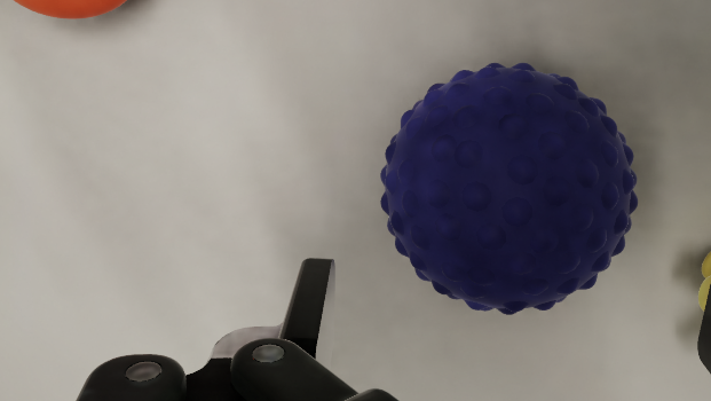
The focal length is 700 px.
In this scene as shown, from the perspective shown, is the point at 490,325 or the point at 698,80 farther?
the point at 490,325

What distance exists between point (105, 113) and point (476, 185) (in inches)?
6.41

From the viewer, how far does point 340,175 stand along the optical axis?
0.943 feet

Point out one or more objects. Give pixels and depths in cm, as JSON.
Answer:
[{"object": "purple ball", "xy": [542, 156], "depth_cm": 19.8}]

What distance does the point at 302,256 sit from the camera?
302 mm

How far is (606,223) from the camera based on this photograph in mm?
207

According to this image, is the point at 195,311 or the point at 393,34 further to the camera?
the point at 195,311

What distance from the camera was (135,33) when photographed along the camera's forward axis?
273 mm

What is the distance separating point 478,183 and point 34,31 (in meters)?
0.186

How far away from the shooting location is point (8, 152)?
0.295 meters

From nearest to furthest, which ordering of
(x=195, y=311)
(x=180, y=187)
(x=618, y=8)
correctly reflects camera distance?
(x=618, y=8)
(x=180, y=187)
(x=195, y=311)

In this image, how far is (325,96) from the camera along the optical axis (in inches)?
10.87

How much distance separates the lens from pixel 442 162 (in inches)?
8.15

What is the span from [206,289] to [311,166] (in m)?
0.075

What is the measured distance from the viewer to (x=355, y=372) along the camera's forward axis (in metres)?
0.321

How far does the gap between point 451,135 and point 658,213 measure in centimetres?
12.5

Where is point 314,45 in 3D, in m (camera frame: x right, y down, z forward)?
(-0.016, -0.060, 0.269)

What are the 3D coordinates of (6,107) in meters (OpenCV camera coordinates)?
(-0.140, -0.038, 0.288)
